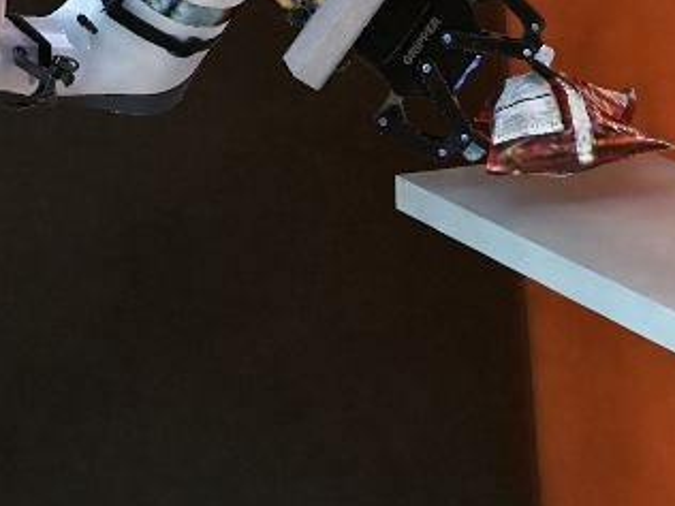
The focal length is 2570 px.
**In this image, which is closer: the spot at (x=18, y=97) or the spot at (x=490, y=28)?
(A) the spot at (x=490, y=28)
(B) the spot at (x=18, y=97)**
B

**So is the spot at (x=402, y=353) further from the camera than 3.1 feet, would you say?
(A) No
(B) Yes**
B

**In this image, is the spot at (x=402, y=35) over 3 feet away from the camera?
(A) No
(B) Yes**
B

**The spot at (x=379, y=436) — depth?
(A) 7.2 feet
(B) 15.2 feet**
A

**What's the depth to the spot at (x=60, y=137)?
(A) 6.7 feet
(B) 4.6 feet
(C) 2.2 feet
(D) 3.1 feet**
A

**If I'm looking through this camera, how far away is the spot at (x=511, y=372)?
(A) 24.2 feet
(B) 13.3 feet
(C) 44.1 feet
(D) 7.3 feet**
D

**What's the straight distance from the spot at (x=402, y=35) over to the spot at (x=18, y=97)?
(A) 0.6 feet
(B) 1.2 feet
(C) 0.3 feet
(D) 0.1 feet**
B

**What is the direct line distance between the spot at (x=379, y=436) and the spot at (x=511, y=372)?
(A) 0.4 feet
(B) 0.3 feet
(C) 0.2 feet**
A

